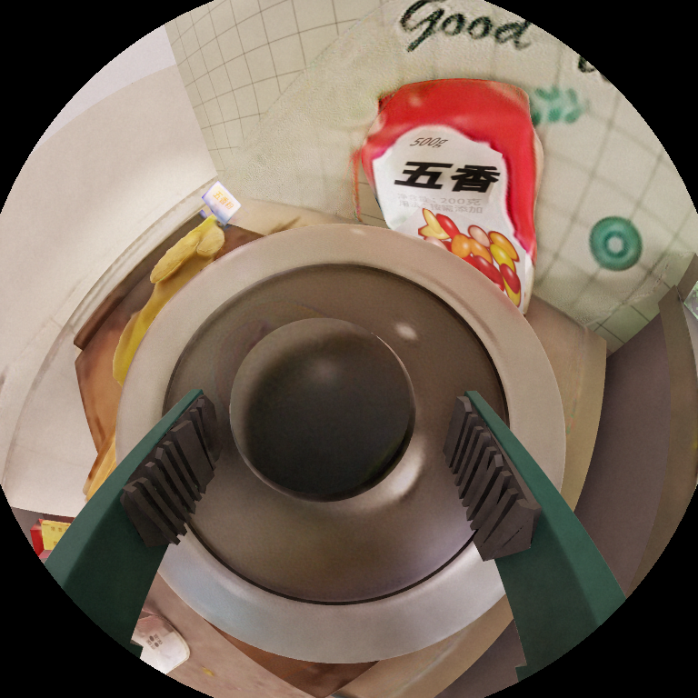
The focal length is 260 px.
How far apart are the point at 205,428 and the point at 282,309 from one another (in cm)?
6.6

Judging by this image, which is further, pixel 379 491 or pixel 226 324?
pixel 226 324

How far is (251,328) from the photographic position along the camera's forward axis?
113 mm

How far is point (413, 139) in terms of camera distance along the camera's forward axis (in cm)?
18.5

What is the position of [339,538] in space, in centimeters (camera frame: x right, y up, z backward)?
(-0.4, -7.0, -7.7)

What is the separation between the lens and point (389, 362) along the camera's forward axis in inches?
2.62

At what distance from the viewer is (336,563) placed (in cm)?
7.3

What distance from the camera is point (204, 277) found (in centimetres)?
14.6

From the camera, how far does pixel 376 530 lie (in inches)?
3.09

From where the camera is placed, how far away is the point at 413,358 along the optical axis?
106 millimetres

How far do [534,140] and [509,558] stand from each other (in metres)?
0.255

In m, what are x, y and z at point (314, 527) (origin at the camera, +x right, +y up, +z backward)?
(-0.013, -0.066, -0.079)

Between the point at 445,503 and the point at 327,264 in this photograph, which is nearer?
the point at 445,503

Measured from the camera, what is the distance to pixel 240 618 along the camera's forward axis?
0.065m

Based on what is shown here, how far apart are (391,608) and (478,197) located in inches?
11.85

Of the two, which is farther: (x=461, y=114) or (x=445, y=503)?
(x=461, y=114)

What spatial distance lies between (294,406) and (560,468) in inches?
5.84
